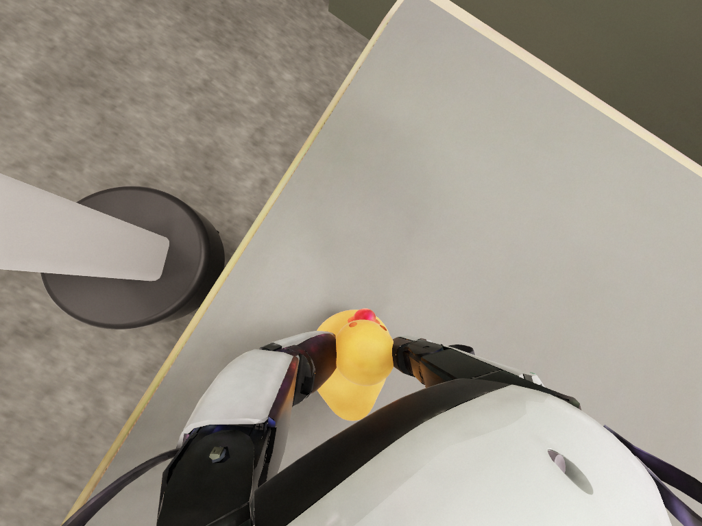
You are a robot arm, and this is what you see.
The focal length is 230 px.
Along the viewing direction, how far away is the yellow duck at [367, 368]? Round it.
about 13 cm
Which is further off, the surface at [572, 355] or the surface at [238, 331]?
the surface at [572, 355]
Which of the surface at [368, 127] or the surface at [590, 114] is the shorter distance from the camera?
the surface at [368, 127]
Which of these is closer to the viewer: the surface at [410, 272] or the surface at [542, 76]?
the surface at [410, 272]
